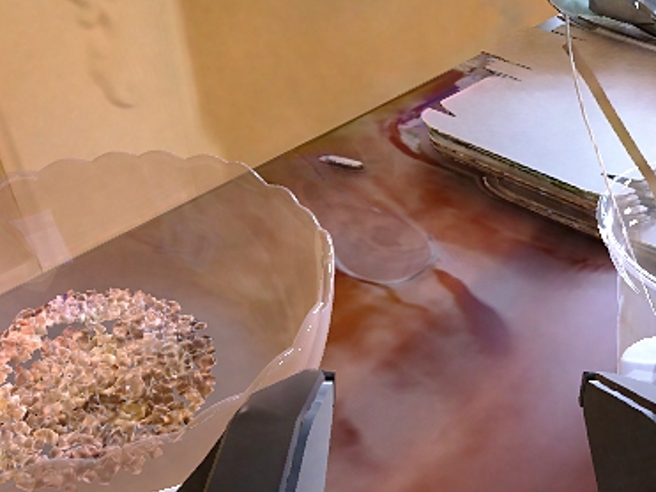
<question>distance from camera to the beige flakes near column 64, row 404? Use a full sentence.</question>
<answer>Seen from the camera, the beige flakes near column 64, row 404 lie at a depth of 30.8 cm.</answer>
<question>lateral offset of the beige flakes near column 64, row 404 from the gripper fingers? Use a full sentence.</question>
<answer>For the fingers to line up with the beige flakes near column 64, row 404, the hand should shift 15.9 cm to the left.</answer>
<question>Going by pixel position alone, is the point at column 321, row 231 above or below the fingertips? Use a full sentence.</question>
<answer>In the photo, the point at column 321, row 231 is above the fingertips.</answer>
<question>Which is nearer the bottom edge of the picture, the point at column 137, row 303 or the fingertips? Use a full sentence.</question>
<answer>The fingertips are nearer the bottom of the picture than the point at column 137, row 303.</answer>
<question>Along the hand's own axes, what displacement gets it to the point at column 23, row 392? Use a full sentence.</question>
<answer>My fingers reach the point at column 23, row 392 once I move 18.1 cm to the left, 12.0 cm down and 18.1 cm forward.</answer>
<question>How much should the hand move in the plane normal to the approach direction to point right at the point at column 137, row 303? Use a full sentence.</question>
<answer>The alignment correction needed for the point at column 137, row 303 in gripper coordinates is 14.9 cm to the left and 10.5 cm down.</answer>
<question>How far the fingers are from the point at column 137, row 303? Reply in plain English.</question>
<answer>Distance from the fingertips to the point at column 137, row 303: 29.9 cm.</answer>
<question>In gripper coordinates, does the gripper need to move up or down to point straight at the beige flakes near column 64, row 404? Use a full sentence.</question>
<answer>In the gripper's frame, pointing straight at the beige flakes near column 64, row 404 requires the gripper to move down.</answer>
